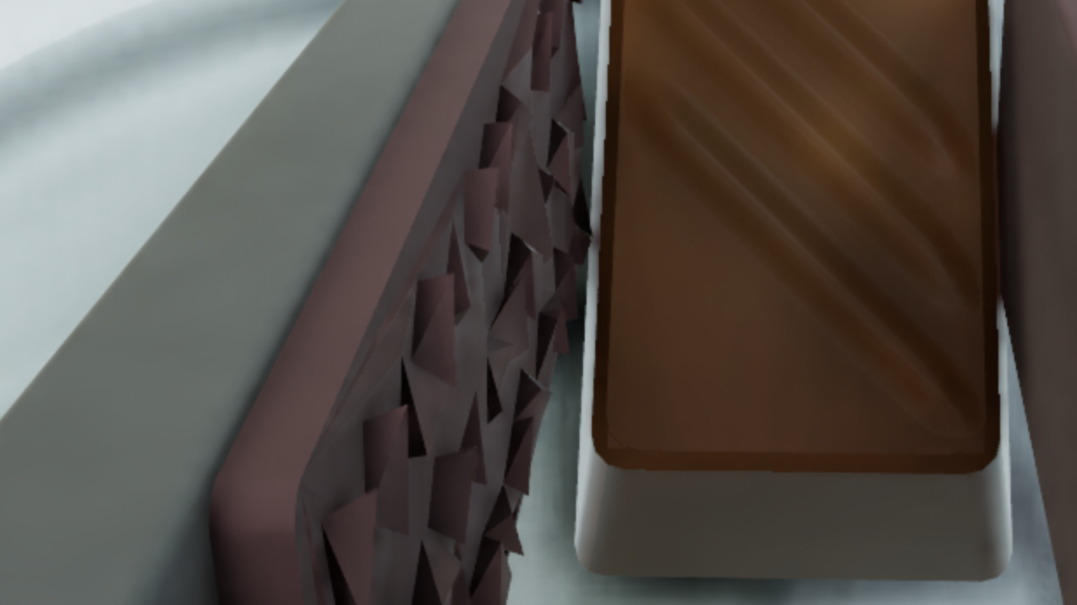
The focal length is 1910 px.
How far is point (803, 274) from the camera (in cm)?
8.6
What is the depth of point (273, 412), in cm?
4.6
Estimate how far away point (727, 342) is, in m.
0.085
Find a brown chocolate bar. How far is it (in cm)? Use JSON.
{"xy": [775, 53], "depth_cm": 9.0}
